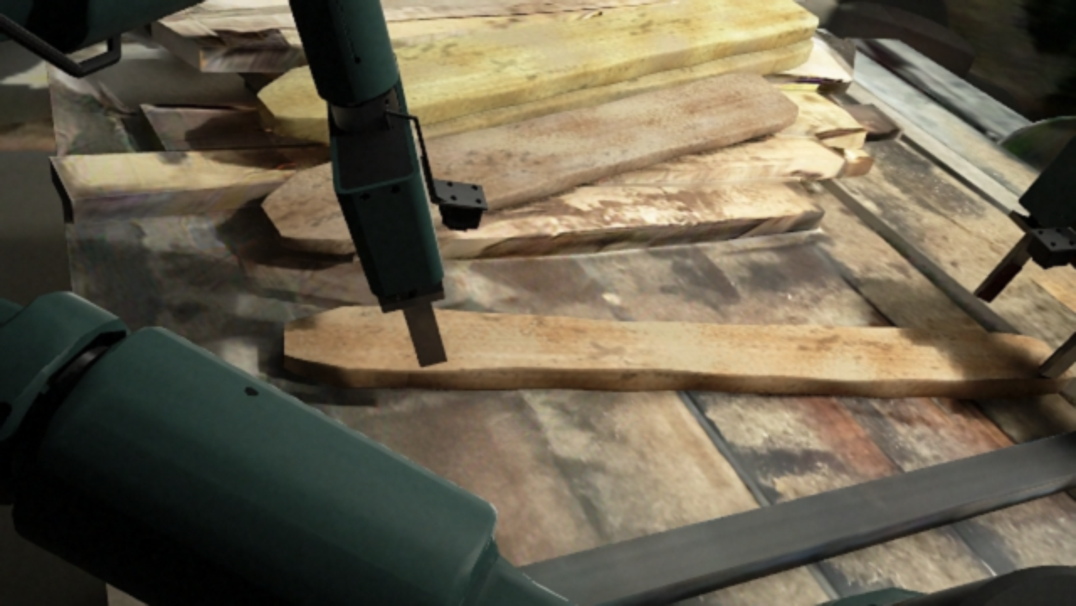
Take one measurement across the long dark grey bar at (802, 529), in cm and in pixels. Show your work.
True span ≈ 4.1 cm
Opposite edges: (795, 498), (811, 563)
Span in the image = √((811 − 795)² + (563 − 498)²) = 67 px
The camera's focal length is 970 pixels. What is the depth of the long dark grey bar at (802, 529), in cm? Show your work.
Distance = focal length × true span ÷ span in the image = 970 × 4.1 ÷ 67 = 59.4 cm
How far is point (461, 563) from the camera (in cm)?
24.7
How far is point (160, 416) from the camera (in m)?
0.24
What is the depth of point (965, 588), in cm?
17.2
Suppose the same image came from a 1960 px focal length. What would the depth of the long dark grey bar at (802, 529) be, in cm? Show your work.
Distance = focal length × true span ÷ span in the image = 1960 × 4.1 ÷ 67 = 119.9 cm
